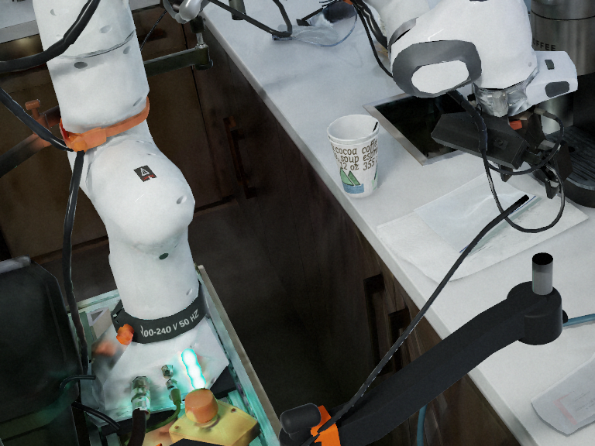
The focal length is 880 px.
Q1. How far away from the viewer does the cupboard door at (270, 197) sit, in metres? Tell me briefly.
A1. 2.35m.

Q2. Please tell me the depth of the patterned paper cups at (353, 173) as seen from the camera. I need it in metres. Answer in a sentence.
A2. I'd estimate 1.48m.

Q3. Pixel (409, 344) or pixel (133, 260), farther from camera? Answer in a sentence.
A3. Pixel (409, 344) is farther.

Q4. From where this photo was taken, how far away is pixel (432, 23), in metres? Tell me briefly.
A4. 1.06m or so.

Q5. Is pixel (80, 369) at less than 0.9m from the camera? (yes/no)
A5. no

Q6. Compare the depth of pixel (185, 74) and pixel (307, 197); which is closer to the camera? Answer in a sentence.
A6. It looks like pixel (307, 197) is nearer.

